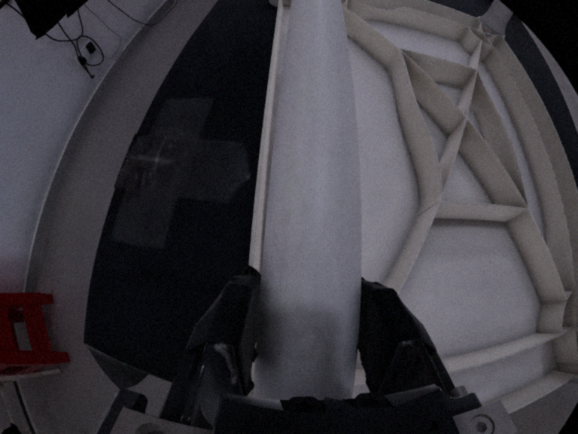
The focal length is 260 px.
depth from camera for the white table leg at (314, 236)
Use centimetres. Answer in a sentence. The white table leg at (314, 236) sits 8.3 centimetres from the camera.
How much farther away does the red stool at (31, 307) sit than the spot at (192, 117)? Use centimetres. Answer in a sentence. The red stool at (31, 307) is more remote from the camera than the spot at (192, 117) by 47.1 centimetres.
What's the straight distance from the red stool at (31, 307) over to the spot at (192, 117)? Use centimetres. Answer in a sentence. Measured point to point, the red stool at (31, 307) and the spot at (192, 117) are 126.8 centimetres apart.
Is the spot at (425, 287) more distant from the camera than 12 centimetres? Yes
